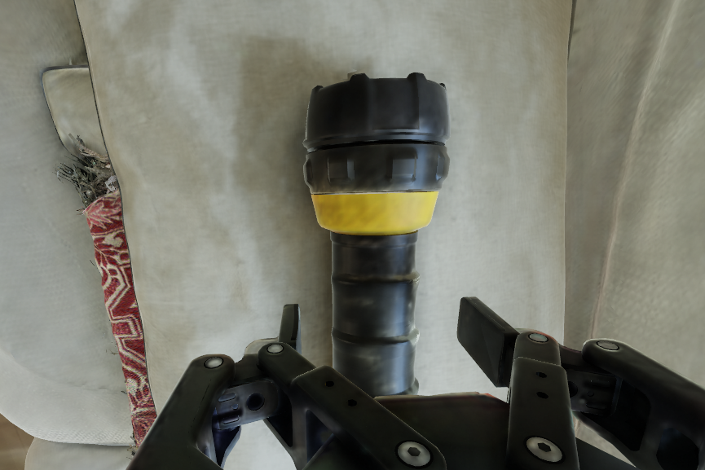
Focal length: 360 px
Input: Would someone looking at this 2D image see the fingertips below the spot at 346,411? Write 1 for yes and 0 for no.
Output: 0
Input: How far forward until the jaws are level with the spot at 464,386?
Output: 2.7 cm
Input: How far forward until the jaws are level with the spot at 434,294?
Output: 3.2 cm
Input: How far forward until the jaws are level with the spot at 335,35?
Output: 6.3 cm
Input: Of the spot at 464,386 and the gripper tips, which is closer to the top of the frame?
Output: The gripper tips
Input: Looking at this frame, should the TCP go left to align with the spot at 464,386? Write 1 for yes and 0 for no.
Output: 0
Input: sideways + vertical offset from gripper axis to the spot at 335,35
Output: 1.5 cm left, 13.2 cm up
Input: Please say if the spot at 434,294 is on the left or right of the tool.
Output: Right
